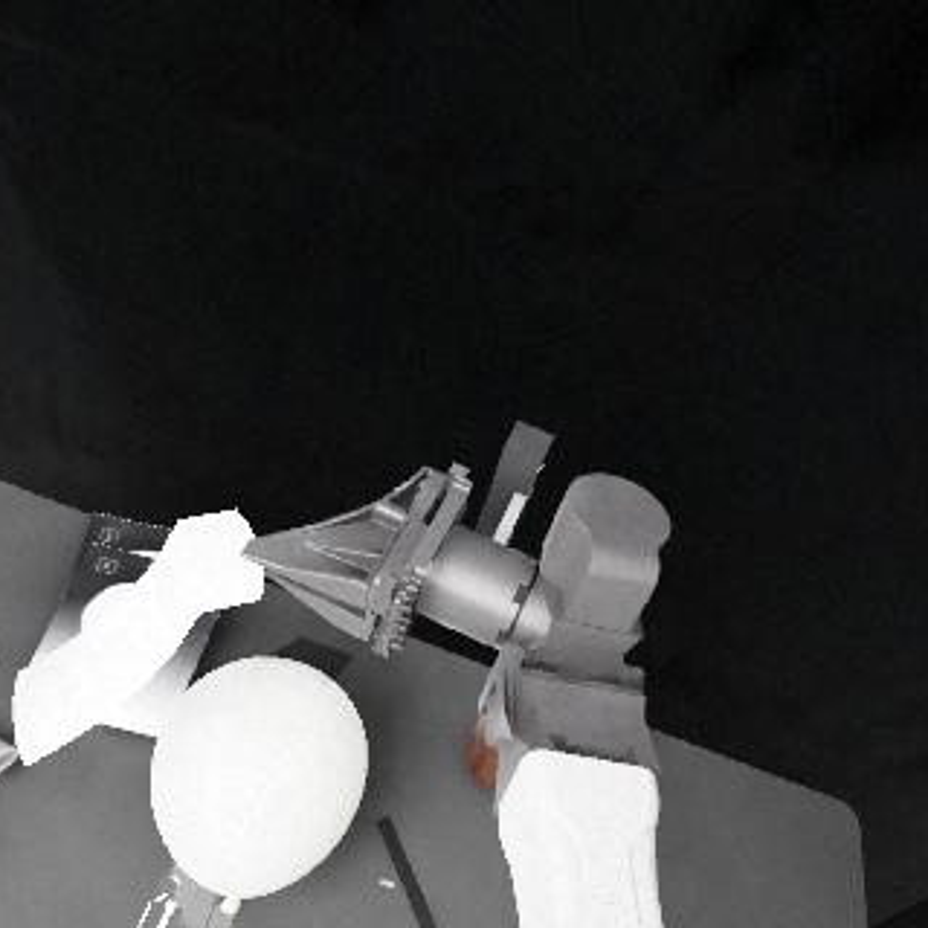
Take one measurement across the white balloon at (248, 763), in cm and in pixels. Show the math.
True size ≈ 15.9 cm
Endpoints: (171, 710), (345, 829)
Size in pixels = √((345 - 171)² + (829 - 710)²) = 211 px
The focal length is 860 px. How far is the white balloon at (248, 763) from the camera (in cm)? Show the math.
Depth = focal length · true size / size in pixels = 860 · 15.9 / 211 = 64.8 cm
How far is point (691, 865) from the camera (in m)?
0.81
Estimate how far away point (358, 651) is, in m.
0.87
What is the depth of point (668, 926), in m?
0.76
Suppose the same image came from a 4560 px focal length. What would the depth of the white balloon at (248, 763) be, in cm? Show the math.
Depth = focal length · true size / size in pixels = 4560 · 15.9 / 211 = 343.6 cm
